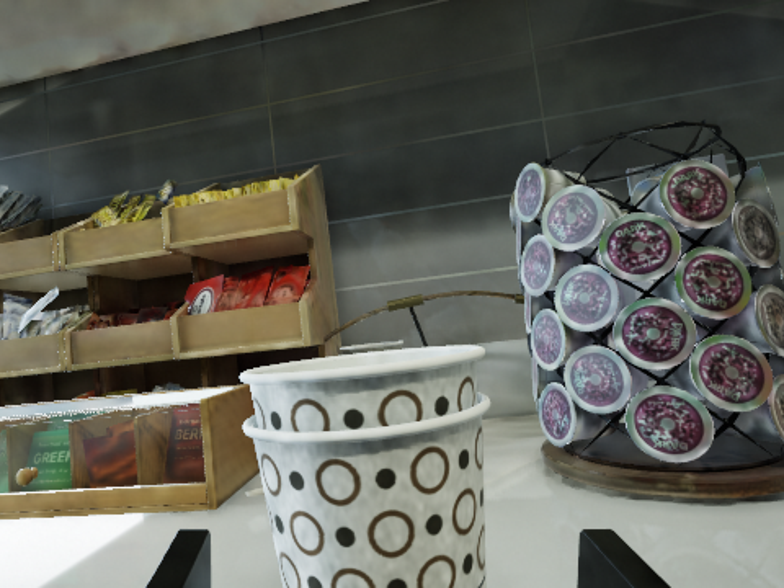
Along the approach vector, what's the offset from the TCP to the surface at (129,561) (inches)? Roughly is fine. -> 8 inches.
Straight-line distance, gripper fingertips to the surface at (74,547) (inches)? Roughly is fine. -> 14 inches.
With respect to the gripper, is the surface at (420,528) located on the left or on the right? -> Right.
